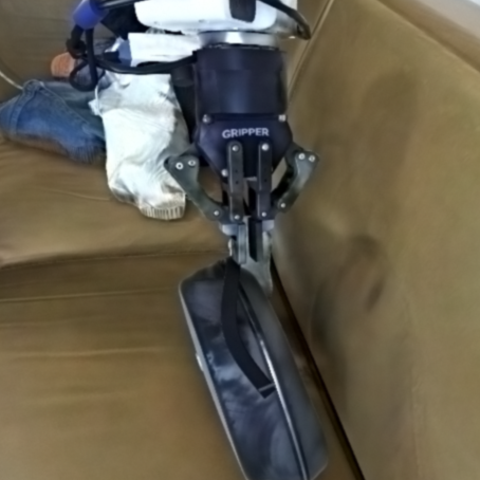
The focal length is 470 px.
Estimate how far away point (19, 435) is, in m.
0.50
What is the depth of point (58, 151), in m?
0.92
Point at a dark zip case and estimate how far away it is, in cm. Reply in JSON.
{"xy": [231, 302], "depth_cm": 41.2}
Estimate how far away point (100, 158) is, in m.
0.92
